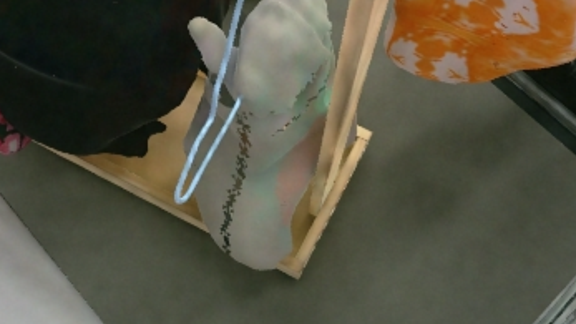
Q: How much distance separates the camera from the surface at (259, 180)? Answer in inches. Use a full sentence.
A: In camera coordinates, the surface at (259, 180) has a depth of 23.4 inches.
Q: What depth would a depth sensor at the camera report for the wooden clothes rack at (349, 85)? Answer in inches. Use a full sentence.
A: The wooden clothes rack at (349, 85) lies at roughly 16.8 inches from the camera.
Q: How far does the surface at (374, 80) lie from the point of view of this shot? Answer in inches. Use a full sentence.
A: The distance between the lens and the surface at (374, 80) is 34.2 inches.
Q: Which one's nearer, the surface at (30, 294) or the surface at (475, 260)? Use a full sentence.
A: Comparing the surface at (30, 294) and the surface at (475, 260), the smaller distance from the camera belongs to the surface at (30, 294).
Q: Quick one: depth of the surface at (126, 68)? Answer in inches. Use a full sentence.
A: In camera coordinates, the surface at (126, 68) has a depth of 18.9 inches.
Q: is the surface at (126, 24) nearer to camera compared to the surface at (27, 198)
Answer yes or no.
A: Yes
